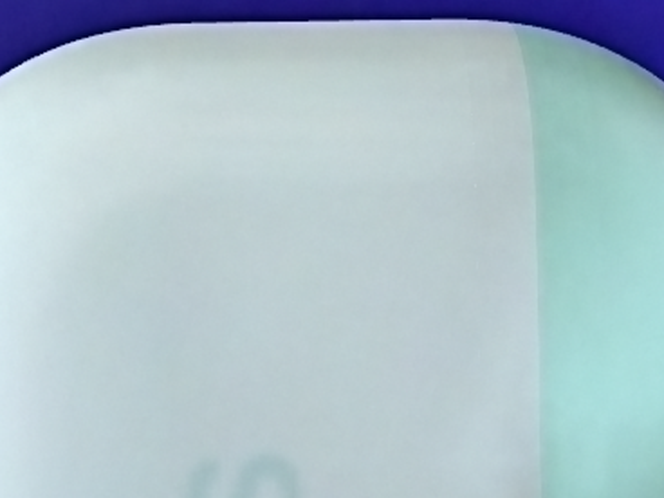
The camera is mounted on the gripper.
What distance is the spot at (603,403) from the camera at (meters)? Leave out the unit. 0.098
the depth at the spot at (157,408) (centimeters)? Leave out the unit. 9.7
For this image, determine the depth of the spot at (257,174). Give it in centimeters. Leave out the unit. 9.8
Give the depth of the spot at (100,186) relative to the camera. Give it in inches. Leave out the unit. 3.8
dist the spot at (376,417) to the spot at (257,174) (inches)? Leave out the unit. 0.5
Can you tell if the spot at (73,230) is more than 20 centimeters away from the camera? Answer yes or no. no
